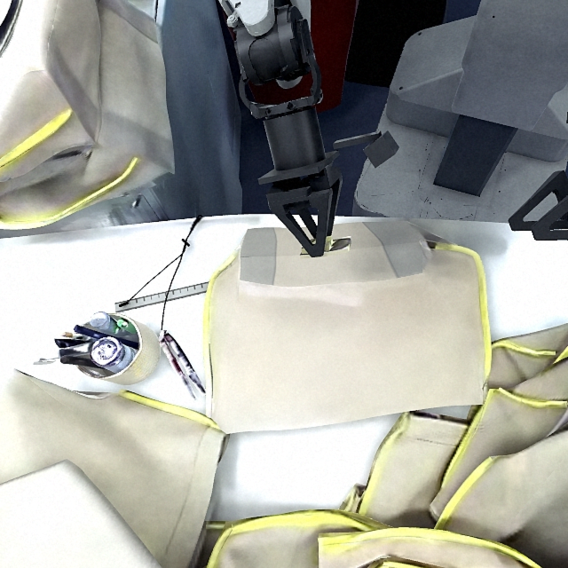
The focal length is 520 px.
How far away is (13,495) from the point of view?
1.650ft

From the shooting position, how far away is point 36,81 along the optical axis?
19.85 inches

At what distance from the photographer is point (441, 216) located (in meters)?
1.333

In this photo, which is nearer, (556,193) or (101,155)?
(556,193)

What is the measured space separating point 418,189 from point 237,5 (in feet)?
3.101

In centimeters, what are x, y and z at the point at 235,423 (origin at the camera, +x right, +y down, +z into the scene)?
(-6.4, 18.6, 69.1)

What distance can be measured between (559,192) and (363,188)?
2.700 ft

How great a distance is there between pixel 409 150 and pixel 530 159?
312mm

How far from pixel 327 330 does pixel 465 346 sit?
18.3 cm

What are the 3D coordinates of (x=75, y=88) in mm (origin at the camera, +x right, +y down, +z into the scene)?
(-229, -215, 573)

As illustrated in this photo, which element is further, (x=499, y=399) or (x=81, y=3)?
(x=499, y=399)

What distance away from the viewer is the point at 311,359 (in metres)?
0.700

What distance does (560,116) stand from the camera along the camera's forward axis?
1.231 metres

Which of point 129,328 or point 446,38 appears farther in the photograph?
point 446,38

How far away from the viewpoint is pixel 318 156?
547 millimetres

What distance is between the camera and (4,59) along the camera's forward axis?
0.535m

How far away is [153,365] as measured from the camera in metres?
0.734
